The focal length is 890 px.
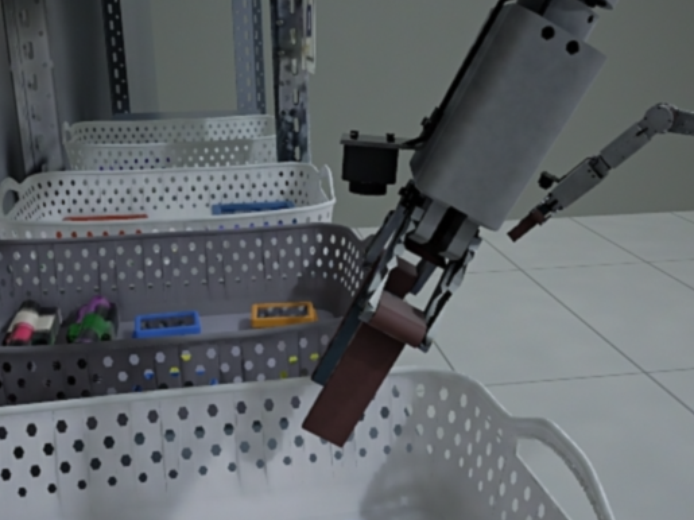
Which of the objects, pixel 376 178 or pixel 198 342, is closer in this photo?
pixel 376 178

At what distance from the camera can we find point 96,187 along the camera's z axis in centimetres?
108.7

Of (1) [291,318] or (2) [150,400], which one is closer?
(2) [150,400]

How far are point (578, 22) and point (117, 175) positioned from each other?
81.0 cm

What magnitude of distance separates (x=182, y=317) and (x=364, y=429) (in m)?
0.309

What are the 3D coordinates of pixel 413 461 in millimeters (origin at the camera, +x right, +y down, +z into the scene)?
(37, 113, 495)

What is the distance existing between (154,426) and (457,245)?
0.667 feet

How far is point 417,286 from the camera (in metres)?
0.443

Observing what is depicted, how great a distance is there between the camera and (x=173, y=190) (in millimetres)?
1103

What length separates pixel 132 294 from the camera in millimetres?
796

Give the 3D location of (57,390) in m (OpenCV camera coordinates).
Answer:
(-0.178, 0.080, 0.549)

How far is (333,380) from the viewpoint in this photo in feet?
1.282

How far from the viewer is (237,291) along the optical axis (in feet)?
2.658

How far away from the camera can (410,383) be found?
1.609ft

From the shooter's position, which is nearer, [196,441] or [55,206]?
[196,441]

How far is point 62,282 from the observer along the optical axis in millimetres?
784

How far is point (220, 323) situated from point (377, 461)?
1.046 feet
